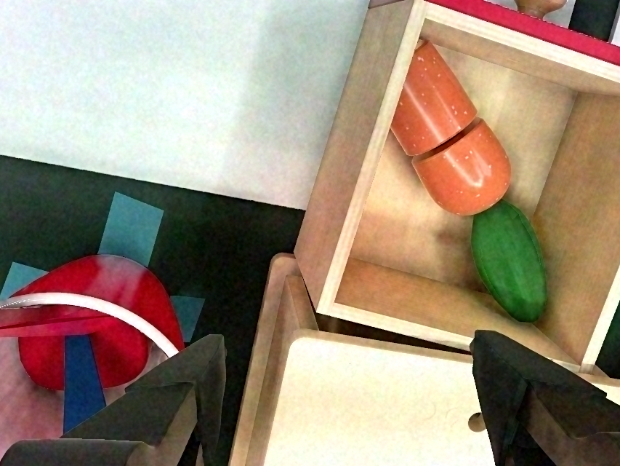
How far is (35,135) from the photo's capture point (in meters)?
0.35

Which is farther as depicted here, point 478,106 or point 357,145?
point 478,106

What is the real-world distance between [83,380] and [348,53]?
184 mm

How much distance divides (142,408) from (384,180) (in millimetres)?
235

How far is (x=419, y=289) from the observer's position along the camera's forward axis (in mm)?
352

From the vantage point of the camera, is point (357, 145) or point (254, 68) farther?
point (254, 68)

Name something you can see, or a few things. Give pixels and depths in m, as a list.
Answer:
- toy vegetable [512, 247]: 0.342 m

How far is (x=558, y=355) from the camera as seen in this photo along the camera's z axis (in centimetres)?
31.2

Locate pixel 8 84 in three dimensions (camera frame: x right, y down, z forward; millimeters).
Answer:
(-132, -65, 345)

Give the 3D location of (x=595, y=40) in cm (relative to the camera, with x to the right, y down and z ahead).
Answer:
(10.1, -6.8, 27.7)

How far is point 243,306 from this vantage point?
1.273ft

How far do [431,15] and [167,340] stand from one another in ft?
0.47

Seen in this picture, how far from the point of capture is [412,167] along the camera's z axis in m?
0.37

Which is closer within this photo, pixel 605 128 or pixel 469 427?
pixel 469 427

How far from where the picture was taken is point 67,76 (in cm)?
34.7

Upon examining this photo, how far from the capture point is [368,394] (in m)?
0.29

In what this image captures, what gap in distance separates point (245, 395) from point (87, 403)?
0.09 metres

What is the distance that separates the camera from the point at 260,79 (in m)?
0.36
